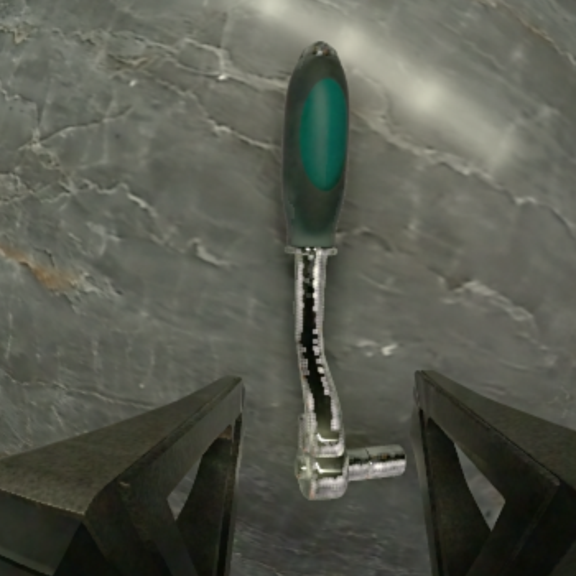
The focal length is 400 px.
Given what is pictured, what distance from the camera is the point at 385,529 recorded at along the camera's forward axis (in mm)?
150

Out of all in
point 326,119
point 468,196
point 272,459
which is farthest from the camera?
point 272,459

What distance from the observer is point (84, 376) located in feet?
0.476

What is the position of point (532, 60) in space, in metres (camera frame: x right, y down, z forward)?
(0.092, -0.086, 0.114)

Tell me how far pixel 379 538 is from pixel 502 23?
220 millimetres

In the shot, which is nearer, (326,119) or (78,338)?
(326,119)

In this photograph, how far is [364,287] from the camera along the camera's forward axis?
0.436 ft

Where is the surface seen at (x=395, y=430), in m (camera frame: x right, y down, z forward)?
(0.040, 0.054, 0.141)

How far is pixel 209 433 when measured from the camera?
0.075 m

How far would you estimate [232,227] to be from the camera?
132mm

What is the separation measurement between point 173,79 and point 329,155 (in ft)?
0.218

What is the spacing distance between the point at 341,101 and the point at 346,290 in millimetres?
61

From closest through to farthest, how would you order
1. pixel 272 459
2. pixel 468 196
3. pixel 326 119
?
pixel 326 119
pixel 468 196
pixel 272 459

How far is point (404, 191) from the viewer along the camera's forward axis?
12.7cm

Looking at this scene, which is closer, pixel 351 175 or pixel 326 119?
pixel 326 119

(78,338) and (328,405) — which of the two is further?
(78,338)

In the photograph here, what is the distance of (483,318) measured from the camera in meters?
0.132

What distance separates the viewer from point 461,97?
0.120 m

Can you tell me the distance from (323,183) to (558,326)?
4.27 inches

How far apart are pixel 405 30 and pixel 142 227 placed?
11.7cm

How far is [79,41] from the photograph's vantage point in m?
0.123

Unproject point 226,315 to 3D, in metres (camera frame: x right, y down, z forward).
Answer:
(-0.021, 0.009, 0.137)

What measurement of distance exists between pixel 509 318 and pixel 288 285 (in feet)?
0.269
